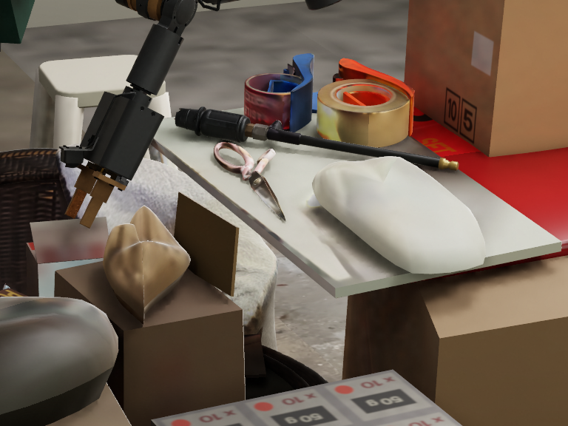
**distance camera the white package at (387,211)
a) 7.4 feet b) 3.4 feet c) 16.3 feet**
a

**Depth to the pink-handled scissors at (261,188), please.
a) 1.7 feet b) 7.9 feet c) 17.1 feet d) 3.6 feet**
b

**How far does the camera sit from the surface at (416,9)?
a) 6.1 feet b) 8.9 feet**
b

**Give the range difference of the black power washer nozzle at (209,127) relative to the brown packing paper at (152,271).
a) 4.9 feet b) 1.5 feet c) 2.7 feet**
b

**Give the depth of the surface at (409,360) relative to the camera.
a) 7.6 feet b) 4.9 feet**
a

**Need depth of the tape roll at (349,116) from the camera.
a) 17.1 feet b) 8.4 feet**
b

